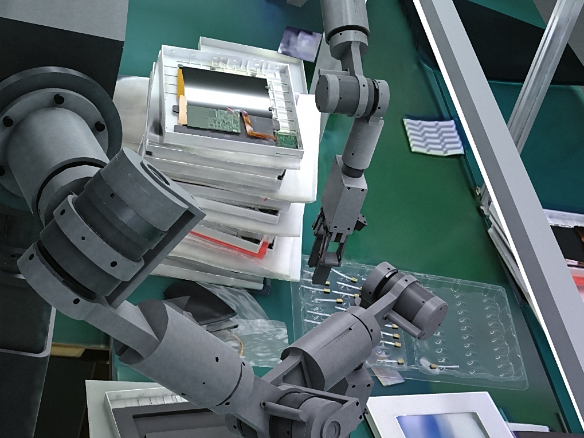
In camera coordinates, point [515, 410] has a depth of 8.1 feet.
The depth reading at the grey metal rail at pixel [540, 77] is 9.2 feet.
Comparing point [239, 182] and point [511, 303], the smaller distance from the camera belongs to point [239, 182].
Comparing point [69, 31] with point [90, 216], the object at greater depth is point [69, 31].
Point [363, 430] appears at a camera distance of 7.6 feet.
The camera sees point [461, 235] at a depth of 9.5 feet.
